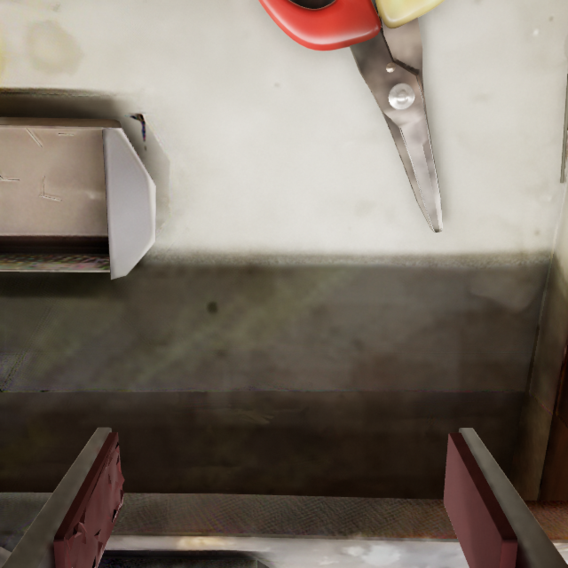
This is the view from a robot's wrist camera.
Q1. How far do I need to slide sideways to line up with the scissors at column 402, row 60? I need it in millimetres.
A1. 50 millimetres right

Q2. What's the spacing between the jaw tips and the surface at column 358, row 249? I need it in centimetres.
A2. 15.9 centimetres

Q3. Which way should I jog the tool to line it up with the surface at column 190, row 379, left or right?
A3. left

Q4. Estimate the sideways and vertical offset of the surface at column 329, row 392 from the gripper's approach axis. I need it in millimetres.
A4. 24 millimetres right, 57 millimetres down

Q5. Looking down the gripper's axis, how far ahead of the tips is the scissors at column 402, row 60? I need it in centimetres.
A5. 13.5 centimetres

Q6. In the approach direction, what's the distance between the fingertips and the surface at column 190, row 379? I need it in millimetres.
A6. 164 millimetres

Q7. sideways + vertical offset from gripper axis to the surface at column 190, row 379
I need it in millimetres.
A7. 50 millimetres left, 49 millimetres down

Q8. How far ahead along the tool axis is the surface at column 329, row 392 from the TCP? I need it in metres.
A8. 0.165 metres

